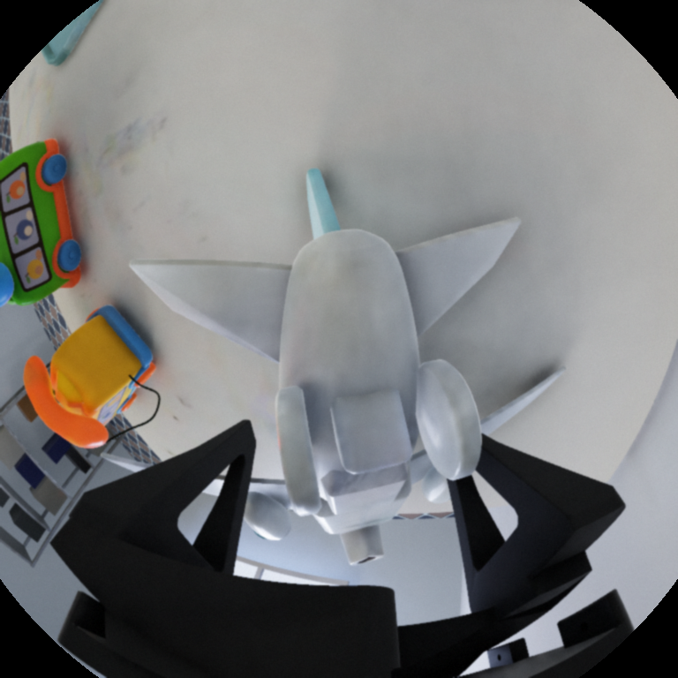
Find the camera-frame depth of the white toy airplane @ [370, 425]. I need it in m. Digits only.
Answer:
0.068
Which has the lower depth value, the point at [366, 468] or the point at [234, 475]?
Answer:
point at [366, 468]
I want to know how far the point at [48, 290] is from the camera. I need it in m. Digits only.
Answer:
0.130
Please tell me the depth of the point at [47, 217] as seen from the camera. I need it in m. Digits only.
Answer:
0.114
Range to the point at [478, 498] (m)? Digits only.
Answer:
0.085
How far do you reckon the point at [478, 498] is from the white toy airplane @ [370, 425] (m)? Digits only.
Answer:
0.060
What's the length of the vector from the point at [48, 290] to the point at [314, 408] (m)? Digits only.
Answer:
0.221
